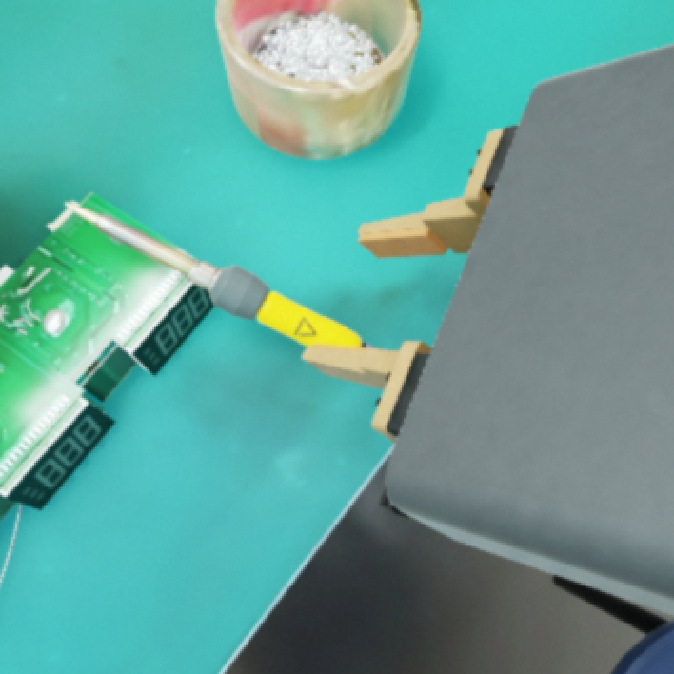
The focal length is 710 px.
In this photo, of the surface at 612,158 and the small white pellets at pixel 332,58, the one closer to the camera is the surface at 612,158.
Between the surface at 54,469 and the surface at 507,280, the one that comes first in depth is the surface at 507,280.
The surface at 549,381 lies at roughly 15.6cm from the camera.
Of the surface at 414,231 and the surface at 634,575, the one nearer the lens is the surface at 634,575.
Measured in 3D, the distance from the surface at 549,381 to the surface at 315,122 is 21.1cm.
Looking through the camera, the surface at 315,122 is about 32.8cm away.
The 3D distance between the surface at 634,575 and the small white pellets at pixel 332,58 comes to 28.6cm.
